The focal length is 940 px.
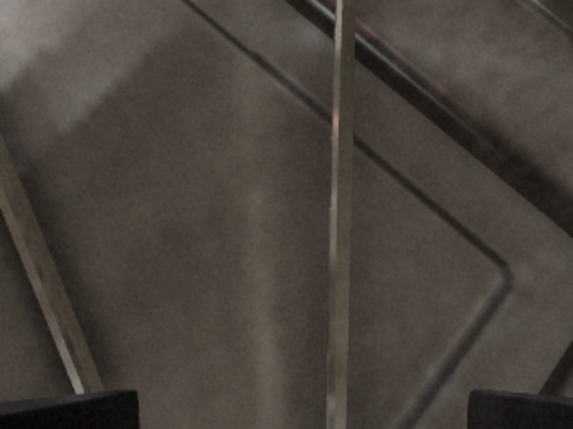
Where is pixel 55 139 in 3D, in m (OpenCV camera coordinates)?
(-0.058, -0.019, 0.233)

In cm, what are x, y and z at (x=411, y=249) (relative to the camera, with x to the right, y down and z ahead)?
(3.3, 0.9, 24.7)

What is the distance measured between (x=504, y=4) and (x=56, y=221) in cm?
12.7

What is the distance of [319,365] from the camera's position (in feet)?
0.748

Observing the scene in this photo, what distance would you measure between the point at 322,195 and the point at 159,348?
0.060 metres

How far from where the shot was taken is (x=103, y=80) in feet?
0.797

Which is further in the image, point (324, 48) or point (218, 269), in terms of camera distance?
point (324, 48)

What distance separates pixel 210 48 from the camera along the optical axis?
25.5cm

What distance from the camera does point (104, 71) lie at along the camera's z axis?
0.244 meters

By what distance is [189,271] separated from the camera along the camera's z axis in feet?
0.751

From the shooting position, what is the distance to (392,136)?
26.1 centimetres

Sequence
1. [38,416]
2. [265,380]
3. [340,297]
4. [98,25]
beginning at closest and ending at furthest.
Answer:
[38,416] < [340,297] < [265,380] < [98,25]

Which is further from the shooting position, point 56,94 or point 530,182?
point 530,182

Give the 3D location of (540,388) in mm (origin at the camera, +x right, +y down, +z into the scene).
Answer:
(65, 44, 243)

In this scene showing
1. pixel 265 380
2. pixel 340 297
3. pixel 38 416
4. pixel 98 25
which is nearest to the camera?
pixel 38 416

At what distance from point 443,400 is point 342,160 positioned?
0.072 m

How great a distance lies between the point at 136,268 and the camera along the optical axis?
22.6cm

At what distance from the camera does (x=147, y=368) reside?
8.56 inches

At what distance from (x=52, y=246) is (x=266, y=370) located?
0.059m

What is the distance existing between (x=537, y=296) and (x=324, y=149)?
0.227 ft

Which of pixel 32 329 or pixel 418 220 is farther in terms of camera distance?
pixel 418 220

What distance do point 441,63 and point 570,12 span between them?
0.038 metres

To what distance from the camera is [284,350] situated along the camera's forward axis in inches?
8.95
